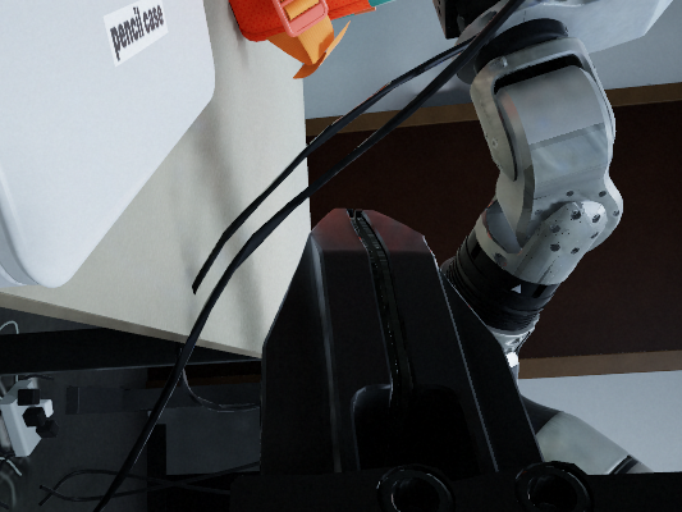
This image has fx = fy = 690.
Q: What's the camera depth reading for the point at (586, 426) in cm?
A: 41.3
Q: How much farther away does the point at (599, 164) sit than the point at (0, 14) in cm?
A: 19.5
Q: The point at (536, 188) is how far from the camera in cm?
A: 33.8
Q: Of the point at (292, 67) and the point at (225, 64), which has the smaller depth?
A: point at (225, 64)
